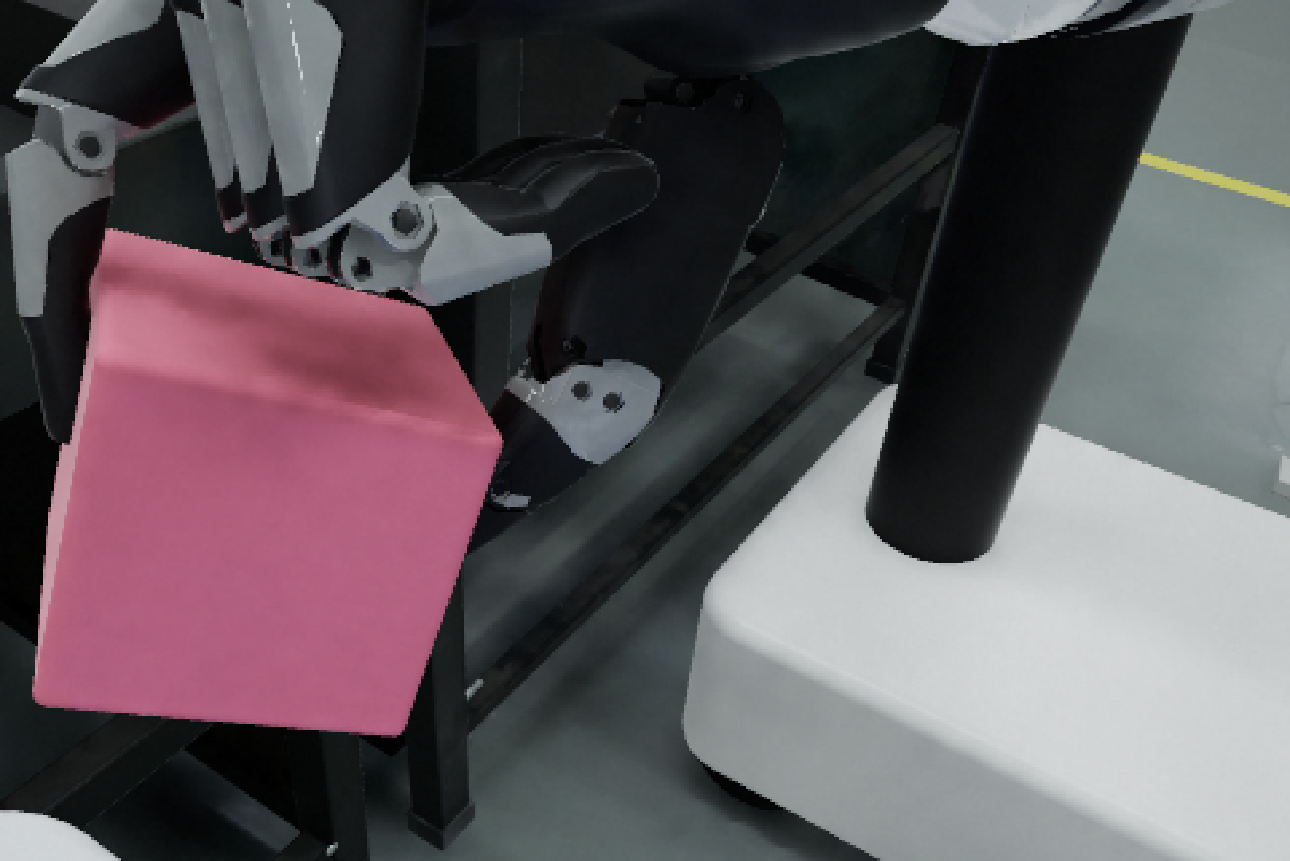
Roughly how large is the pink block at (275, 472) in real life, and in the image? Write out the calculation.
Physical size ≈ 7.8 cm
Endpoints: (231, 721), (311, 279)
Size in the image = √((311 − 231)² + (721 − 279)²) = 449 px
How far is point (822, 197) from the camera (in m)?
1.777
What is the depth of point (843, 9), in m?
0.156
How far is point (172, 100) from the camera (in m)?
0.178
